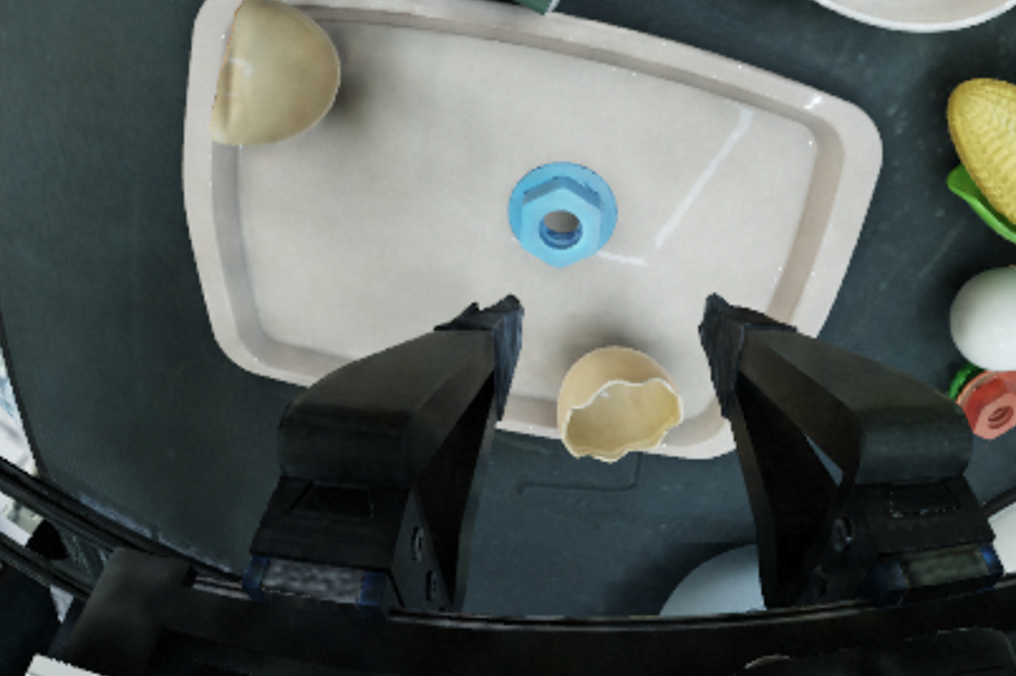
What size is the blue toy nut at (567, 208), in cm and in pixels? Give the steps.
Real size: about 3.4 cm
Edge pixels: (514, 236), (609, 188)
Apparent size = sqrt((609 - 514)^2 + (236 - 188)^2) = 106 px
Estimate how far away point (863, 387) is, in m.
0.085
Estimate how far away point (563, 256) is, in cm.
18.2
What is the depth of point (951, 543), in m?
0.065
